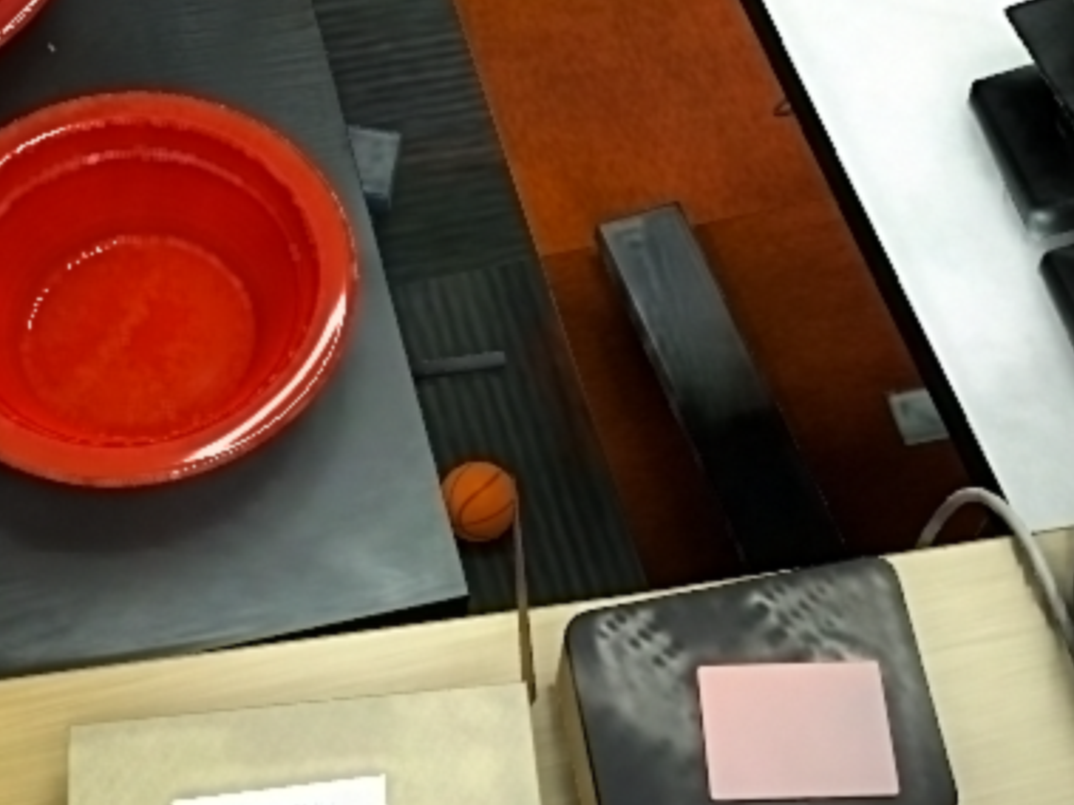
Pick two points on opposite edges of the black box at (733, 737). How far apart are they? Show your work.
Real size ≈ 12.5 cm
Edge pixels: (575, 773), (928, 694)
Size in the image = √((928 − 575)² + (773 − 694)²) = 362 px
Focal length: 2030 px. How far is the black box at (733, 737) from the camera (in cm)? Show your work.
Depth = focal length × real size / size in the image = 2030 × 12.5 / 362 = 70.1 cm
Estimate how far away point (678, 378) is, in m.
1.627
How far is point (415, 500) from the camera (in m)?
0.803
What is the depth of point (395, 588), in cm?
78.4
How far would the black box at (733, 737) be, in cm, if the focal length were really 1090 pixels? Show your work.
Depth = focal length × real size / size in the image = 1090 × 12.5 / 362 = 37.6 cm
